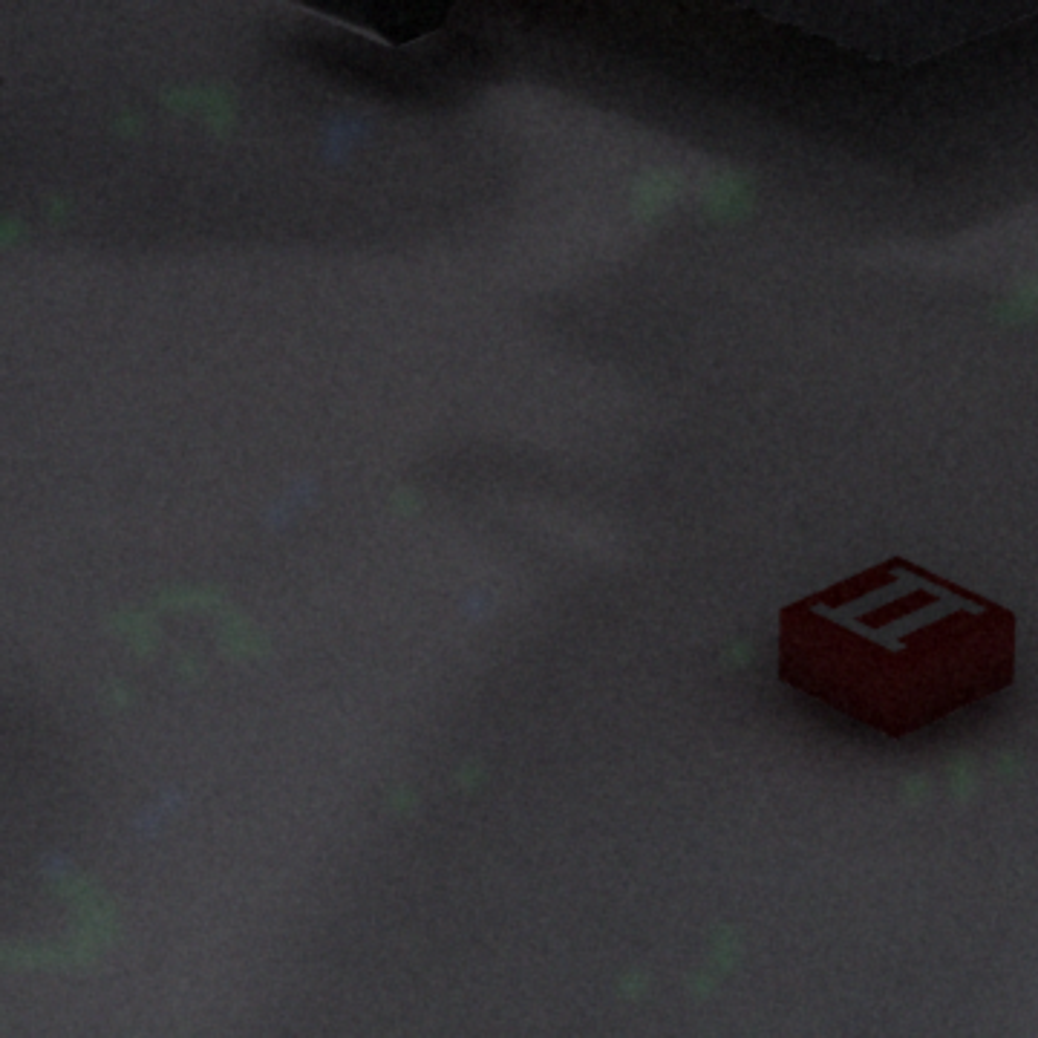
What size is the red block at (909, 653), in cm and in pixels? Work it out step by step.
Actual size ≈ 2.0 cm
Opposite edges: (801, 599), (991, 694)
Size in pixels = √((991 - 801)² + (694 - 599)²) = 212 px
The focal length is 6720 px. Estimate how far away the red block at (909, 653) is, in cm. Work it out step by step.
Depth = focal length · actual size / size in pixels = 6720 · 2.0 / 212 = 63.4 cm
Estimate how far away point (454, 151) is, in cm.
72.8
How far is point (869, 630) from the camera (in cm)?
61.7
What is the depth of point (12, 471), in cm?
65.9
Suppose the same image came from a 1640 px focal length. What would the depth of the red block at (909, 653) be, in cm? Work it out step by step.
Depth = focal length · actual size / size in pixels = 1640 · 2.0 / 212 = 15.5 cm
